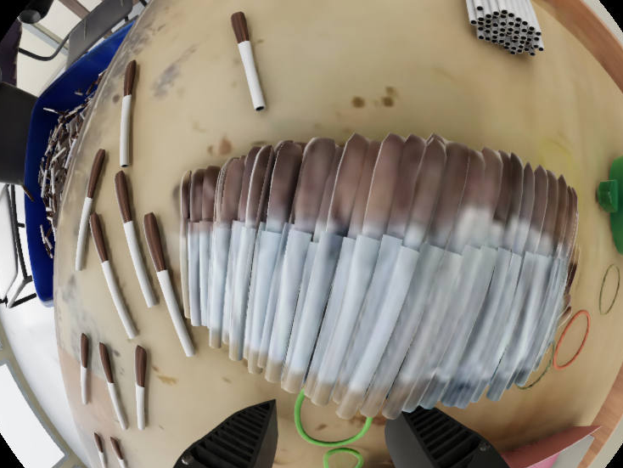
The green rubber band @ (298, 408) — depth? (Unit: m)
I'd say 0.098 meters.
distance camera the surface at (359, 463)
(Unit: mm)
Roughly 99 millimeters from the viewpoint.
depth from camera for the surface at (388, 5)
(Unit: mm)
Somewhere near 95 millimeters.
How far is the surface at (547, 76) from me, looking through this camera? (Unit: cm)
Depth: 9.4 centimeters.
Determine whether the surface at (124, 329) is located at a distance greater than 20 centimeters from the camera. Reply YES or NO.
NO
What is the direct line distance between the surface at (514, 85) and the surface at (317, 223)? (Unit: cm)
Roughly 14.6 centimeters in a straight line.
